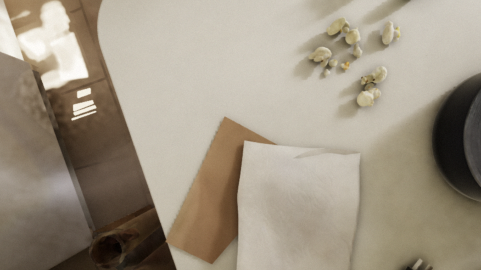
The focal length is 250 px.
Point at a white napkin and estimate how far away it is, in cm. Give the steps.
Pixel: (294, 248)
Endpoints: (238, 219), (356, 225)
Span in the image = √((356 − 238)² + (225 − 219)²) = 118 px
Actual span ≈ 13.4 cm
Depth = focal length × actual span / span in the image = 250 × 13.4 / 118 = 28.4 cm
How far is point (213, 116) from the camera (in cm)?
29.6
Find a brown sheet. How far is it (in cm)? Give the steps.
Pixel: (218, 187)
Endpoints: (193, 255), (252, 131)
Span in the image = √((252 − 193)² + (255 − 131)²) = 137 px
Actual span ≈ 16.4 cm
Depth = focal length × actual span / span in the image = 250 × 16.4 / 137 = 29.9 cm
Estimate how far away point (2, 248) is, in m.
0.668
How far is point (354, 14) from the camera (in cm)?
28.7
